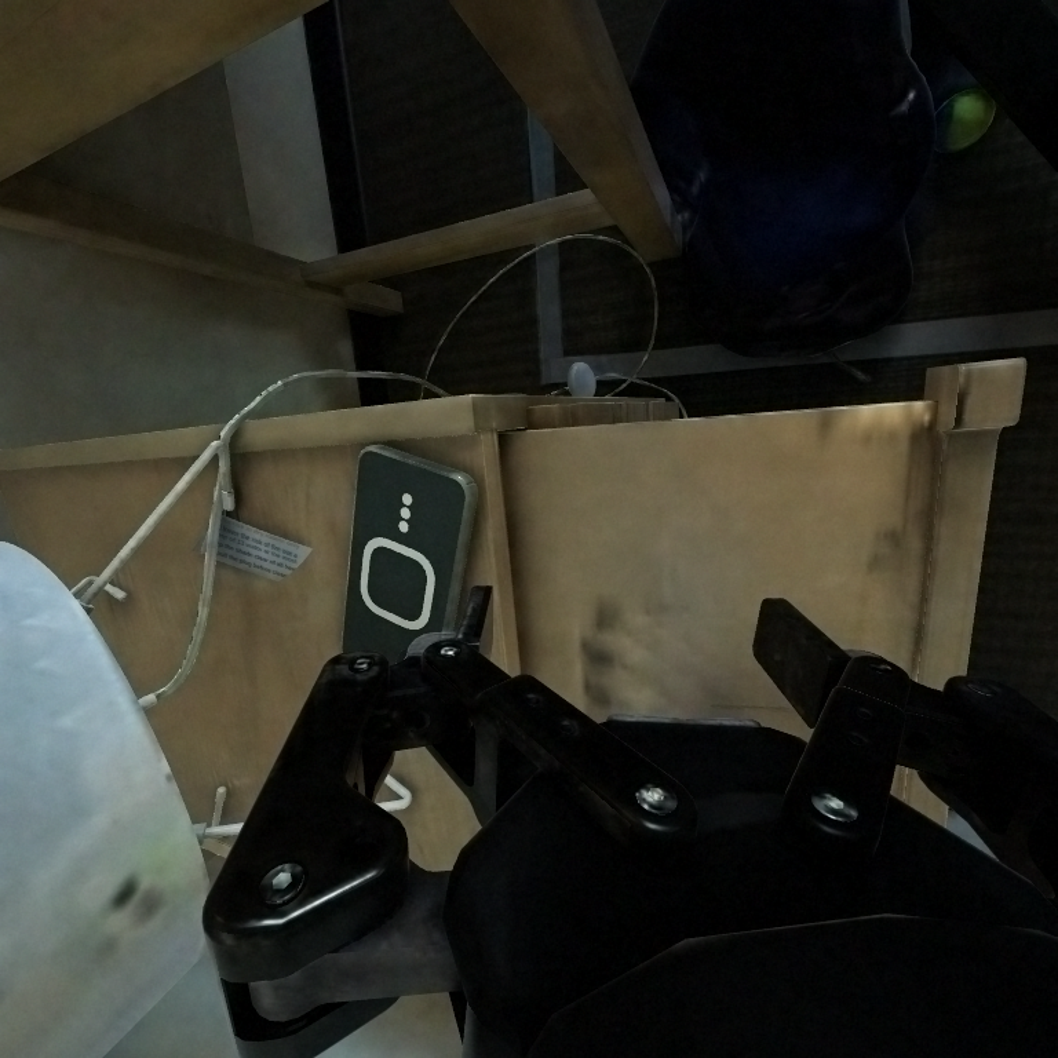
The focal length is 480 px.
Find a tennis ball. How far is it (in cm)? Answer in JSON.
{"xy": [973, 115], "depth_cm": 60.2}
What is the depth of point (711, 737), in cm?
9.0
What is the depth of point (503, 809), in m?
0.075
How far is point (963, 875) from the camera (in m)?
0.066
